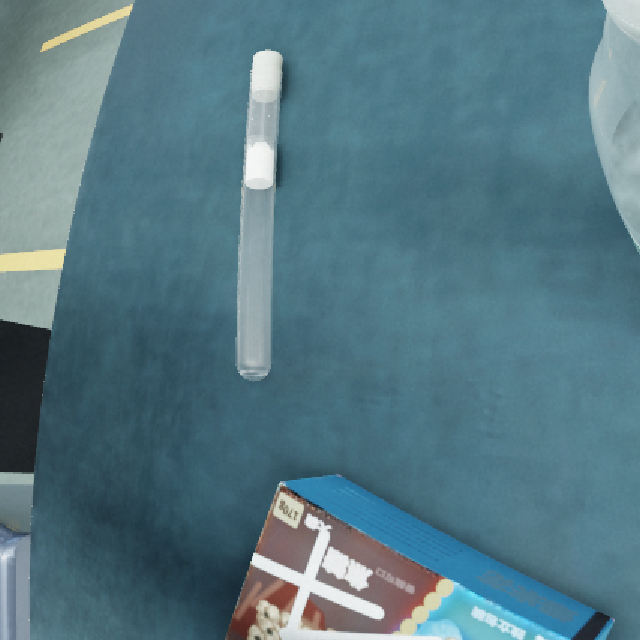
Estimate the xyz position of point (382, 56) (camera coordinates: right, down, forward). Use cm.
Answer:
(3.3, -16.1, 40.5)

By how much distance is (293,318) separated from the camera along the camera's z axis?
15.95 inches

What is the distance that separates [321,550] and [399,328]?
0.123 meters

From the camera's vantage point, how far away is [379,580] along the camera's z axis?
28.8 centimetres

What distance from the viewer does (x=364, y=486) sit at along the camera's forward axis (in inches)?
14.14

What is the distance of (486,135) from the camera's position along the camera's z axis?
355mm

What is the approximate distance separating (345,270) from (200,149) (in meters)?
0.165

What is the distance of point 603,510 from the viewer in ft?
0.940

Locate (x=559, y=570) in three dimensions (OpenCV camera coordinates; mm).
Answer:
(108, 116, 293)

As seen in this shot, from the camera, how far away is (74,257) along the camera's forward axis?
21.56 inches

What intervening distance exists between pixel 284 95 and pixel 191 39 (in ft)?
0.427

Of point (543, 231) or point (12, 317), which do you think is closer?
point (543, 231)

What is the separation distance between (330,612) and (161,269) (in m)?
0.272

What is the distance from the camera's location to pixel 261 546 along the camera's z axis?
32.7 cm

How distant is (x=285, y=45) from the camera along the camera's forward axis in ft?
1.493

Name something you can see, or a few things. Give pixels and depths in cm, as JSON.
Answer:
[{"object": "clear tube", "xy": [257, 366], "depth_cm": 39.2}]
